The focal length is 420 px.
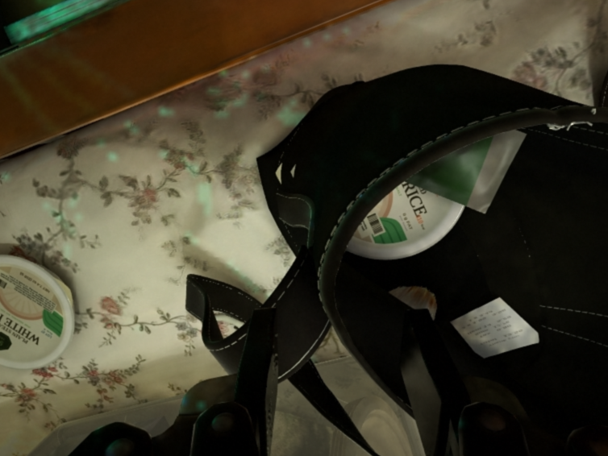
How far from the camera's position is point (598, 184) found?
34.8 cm

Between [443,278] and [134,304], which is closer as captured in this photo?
[443,278]

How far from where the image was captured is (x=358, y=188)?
0.153m

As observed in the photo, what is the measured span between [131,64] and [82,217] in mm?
221

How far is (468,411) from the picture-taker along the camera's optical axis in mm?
84

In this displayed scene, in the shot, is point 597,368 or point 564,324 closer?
point 597,368

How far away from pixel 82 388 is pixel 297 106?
17.90 inches

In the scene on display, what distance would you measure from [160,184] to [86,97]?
0.465 feet

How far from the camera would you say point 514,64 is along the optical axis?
0.396 meters

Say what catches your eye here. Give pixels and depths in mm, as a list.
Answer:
- till slip [503, 322]: 444 mm

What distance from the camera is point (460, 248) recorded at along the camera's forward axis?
40.7 centimetres

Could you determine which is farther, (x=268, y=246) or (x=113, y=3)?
(x=268, y=246)

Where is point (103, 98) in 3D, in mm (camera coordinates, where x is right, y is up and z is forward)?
(-152, 98, 318)

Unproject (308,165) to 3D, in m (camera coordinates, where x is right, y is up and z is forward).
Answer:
(0.003, 0.049, 0.329)

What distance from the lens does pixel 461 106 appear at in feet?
0.601

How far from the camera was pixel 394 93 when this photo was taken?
26.7 cm

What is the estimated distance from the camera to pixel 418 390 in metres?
0.108
